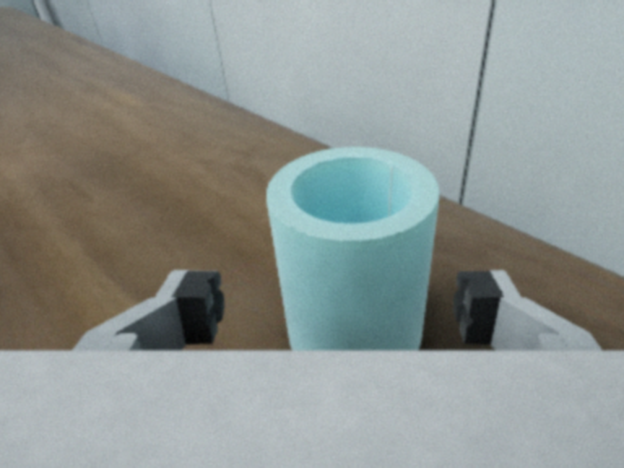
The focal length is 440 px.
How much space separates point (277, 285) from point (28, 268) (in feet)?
0.478

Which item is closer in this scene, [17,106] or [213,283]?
[213,283]

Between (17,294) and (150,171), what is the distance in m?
0.132

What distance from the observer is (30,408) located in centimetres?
8.6

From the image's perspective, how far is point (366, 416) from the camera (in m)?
0.081

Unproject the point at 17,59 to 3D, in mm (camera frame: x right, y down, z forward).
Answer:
(-384, -228, 610)

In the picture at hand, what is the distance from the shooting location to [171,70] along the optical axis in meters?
0.722

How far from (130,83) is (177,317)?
17.80 inches

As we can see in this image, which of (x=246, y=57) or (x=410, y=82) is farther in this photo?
(x=246, y=57)

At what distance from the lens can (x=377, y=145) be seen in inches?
16.97

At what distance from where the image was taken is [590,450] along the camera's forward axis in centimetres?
7.2

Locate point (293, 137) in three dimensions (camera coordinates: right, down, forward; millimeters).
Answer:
(-15, -82, 380)

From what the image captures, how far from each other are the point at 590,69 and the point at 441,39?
0.369ft

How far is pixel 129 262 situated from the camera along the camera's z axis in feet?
0.868

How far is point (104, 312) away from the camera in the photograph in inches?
9.23

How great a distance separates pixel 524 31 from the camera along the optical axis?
0.272 metres

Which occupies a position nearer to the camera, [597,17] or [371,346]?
[371,346]
